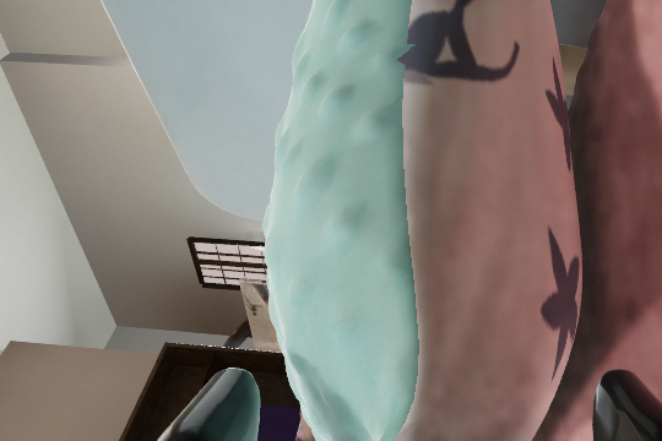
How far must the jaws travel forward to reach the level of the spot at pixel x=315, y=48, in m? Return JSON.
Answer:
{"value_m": 0.077}
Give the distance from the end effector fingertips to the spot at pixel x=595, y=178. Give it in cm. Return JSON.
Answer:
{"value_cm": 11.3}
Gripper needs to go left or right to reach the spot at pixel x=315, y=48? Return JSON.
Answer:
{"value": "left"}
